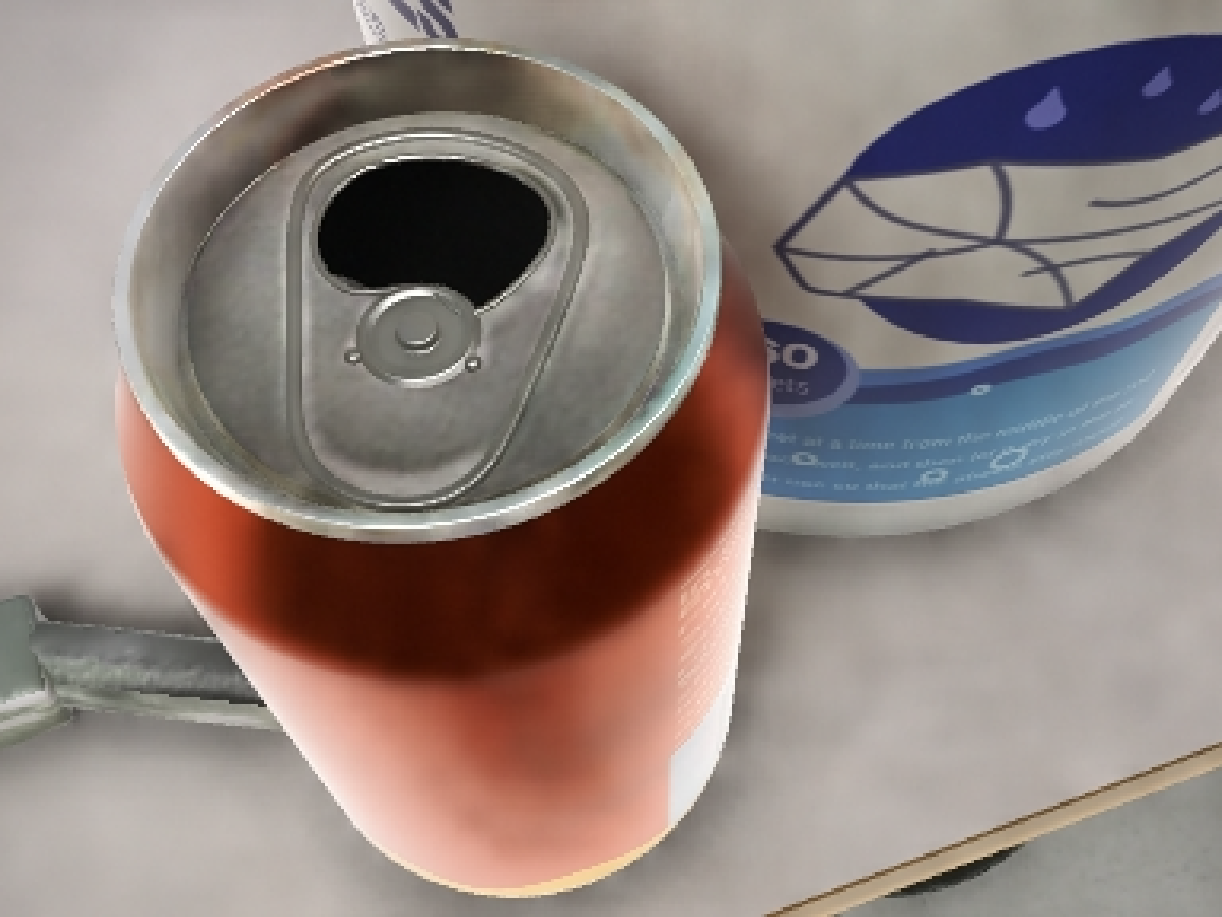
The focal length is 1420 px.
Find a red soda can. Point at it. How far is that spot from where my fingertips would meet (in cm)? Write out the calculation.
Where the fingertips would meet: pixel (647, 798), depth: about 8.2 cm
Red soda can: pixel (482, 355), depth: about 12.8 cm
Ahead = object depth - fingertip depth = 12.8 - 8.2 = 4.6 cm
Right of the fingertips: about -1.6 cm
Down from the fingertips: about -2.9 cm
Distance = sqrt(ahead^2 + right^2 + down^2) = sqrt(4.6^2 + (-1.6)^2 + (-2.9)^2) = 5.7 cm
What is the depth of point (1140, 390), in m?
0.226
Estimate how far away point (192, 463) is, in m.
0.117
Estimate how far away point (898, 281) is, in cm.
17.6
